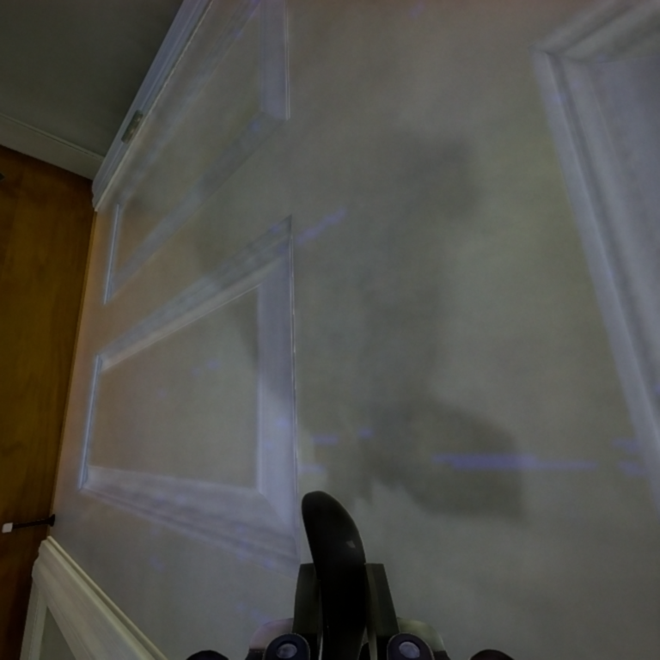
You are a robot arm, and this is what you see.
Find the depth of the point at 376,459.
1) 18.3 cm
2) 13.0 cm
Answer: 1) 18.3 cm
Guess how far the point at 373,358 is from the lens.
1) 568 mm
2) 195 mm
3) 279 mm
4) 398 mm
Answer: 2) 195 mm
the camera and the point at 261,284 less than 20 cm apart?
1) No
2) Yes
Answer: 1) No
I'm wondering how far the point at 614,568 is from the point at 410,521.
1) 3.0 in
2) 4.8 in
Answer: 1) 3.0 in
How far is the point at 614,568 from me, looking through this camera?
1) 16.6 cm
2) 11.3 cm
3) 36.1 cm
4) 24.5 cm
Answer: 2) 11.3 cm
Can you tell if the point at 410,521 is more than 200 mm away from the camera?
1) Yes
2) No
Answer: 2) No
